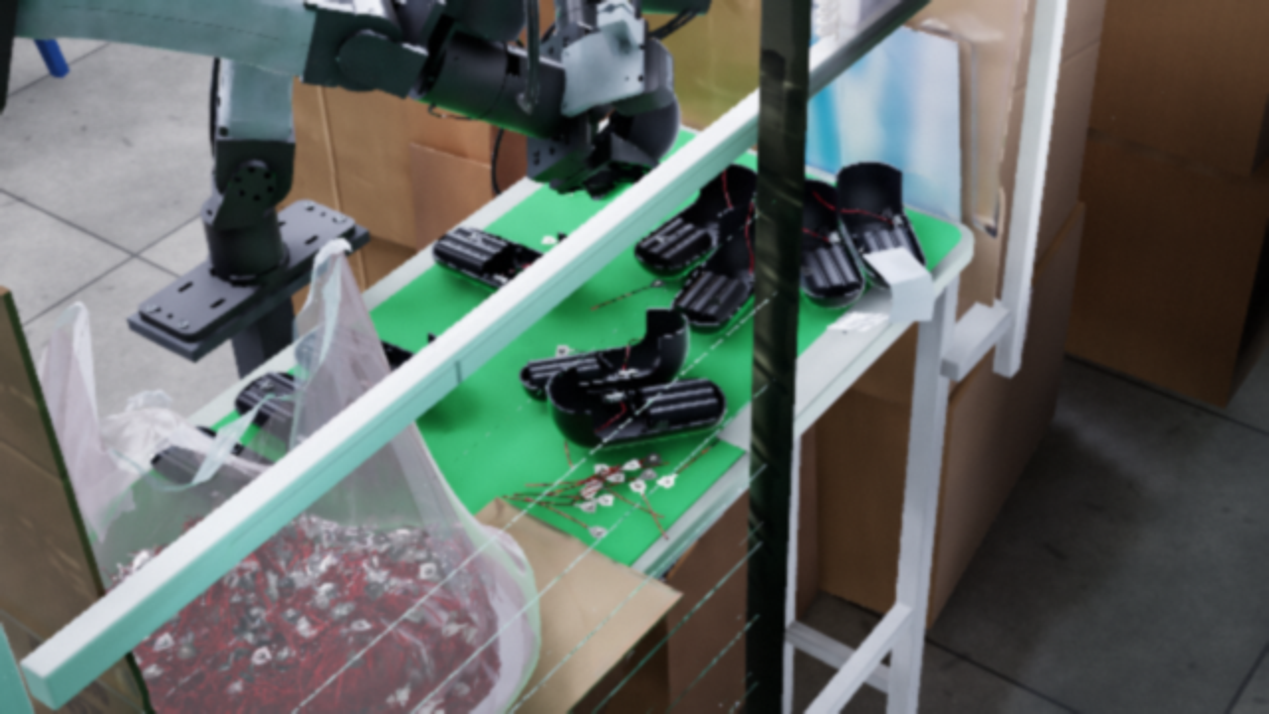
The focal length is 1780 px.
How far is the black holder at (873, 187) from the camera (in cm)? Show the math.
True span ≈ 5.7 cm
Edges: (844, 233), (907, 215)
Span in the image = √((907 − 844)² + (233 − 215)²) = 66 px
Distance = focal length × true span / span in the image = 1780 × 5.7 / 66 = 153.7 cm
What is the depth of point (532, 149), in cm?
127.0
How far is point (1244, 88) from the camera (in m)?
2.234
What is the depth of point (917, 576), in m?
1.795
